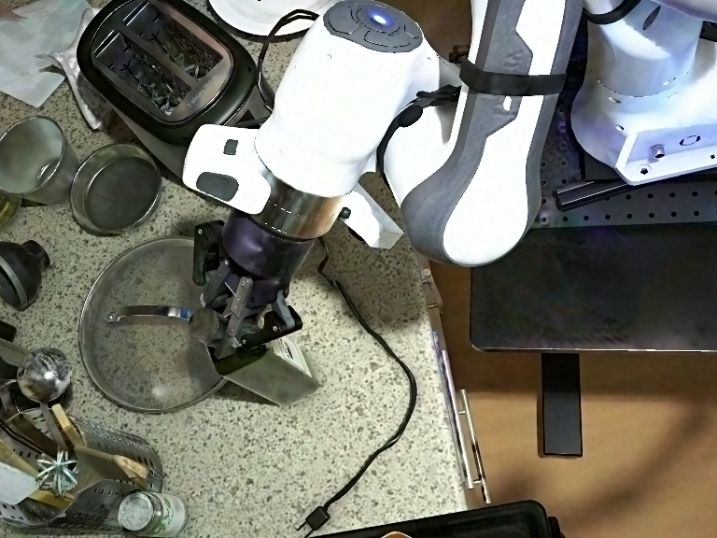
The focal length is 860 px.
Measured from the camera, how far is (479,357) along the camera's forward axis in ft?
6.15

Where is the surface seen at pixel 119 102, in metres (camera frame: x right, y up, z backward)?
(-0.275, 0.192, -0.990)

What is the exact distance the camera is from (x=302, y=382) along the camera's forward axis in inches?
37.85

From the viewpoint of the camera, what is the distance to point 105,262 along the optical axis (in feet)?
3.75

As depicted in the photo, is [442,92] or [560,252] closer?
[442,92]

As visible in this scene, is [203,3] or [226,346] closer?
[226,346]

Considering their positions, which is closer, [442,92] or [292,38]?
[442,92]

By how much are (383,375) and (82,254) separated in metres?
0.45

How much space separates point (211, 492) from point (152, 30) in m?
0.56

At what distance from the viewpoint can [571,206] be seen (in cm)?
107.1

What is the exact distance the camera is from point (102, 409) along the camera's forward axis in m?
1.07

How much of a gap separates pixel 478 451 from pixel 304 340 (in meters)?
0.54

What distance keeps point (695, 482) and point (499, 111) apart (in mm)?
1388

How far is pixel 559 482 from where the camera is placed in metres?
1.76

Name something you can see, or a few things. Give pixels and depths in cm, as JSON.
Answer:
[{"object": "steel ladle", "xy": [47, 375], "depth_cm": 86.3}, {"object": "small steel cup", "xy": [44, 164], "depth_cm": 120.6}, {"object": "black power cord", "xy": [321, 514], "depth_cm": 96.5}, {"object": "shallow dish", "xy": [118, 197], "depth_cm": 116.9}]

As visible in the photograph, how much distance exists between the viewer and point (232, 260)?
2.449 ft

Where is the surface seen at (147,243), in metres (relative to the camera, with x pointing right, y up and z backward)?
(-0.271, 0.033, -1.109)

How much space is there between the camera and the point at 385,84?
1.959ft
